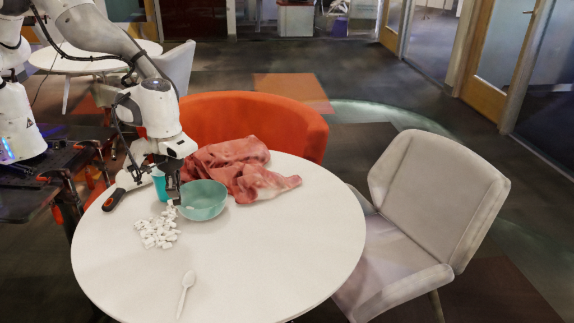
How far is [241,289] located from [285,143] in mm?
1197

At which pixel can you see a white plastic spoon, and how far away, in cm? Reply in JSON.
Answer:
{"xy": [187, 277], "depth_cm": 102.6}

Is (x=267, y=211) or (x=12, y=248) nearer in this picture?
(x=267, y=211)

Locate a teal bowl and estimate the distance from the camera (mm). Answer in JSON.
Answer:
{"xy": [201, 192], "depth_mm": 1332}

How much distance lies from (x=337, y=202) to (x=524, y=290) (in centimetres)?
130.9

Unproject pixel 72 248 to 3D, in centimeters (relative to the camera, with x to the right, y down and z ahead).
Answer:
(-61.6, 24.9, 112.4)

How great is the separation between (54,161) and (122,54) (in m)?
0.564

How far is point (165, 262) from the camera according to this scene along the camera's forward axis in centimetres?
108.1

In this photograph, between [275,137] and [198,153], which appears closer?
[198,153]

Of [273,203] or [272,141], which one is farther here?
[272,141]

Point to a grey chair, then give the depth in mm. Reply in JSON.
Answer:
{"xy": [403, 250], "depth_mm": 1559}

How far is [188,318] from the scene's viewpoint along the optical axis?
3.031 ft

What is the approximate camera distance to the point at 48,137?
1539 millimetres

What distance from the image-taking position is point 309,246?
1.145 m

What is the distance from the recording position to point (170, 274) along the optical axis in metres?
1.042

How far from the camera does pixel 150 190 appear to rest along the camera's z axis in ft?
4.540

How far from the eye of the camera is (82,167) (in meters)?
1.373

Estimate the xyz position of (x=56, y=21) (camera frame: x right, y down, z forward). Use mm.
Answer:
(-556, -338, 942)

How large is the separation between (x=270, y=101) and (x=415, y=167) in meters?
0.878

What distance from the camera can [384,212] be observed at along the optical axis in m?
1.752
